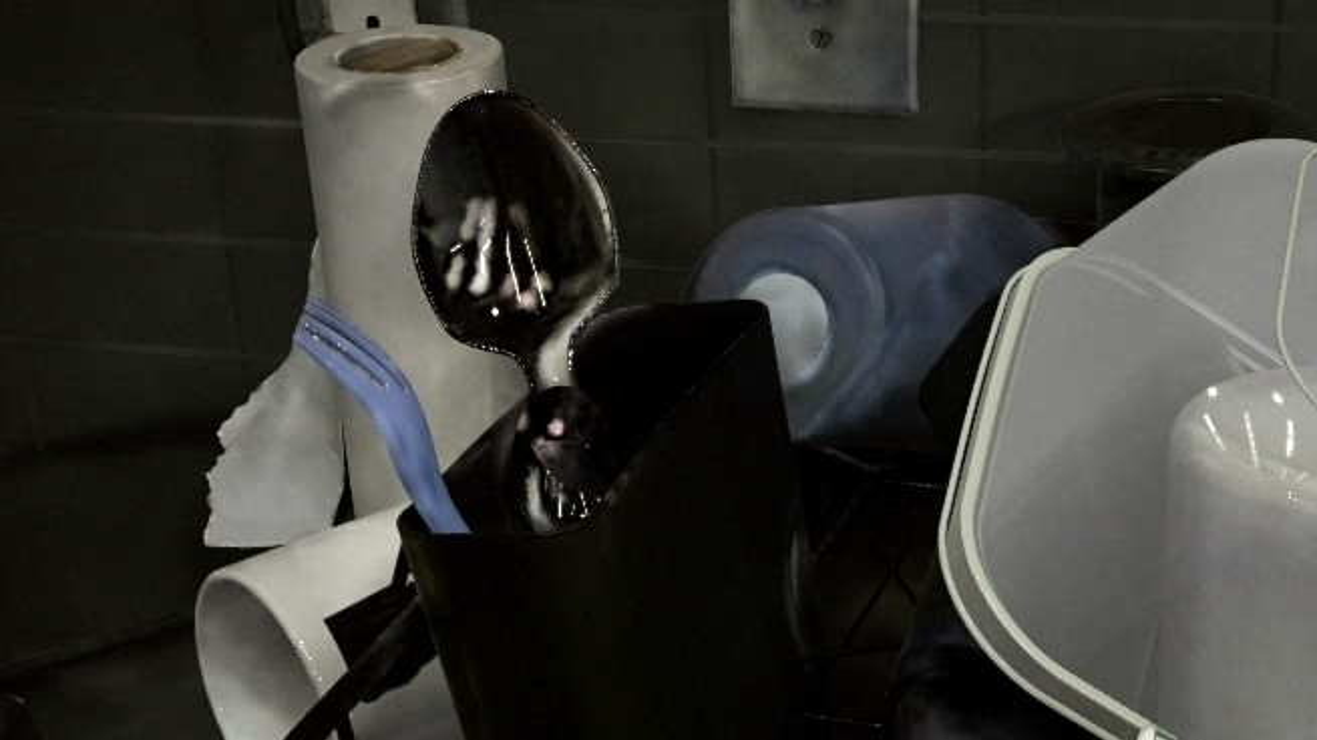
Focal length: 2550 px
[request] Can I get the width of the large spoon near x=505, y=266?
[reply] 6.2 cm
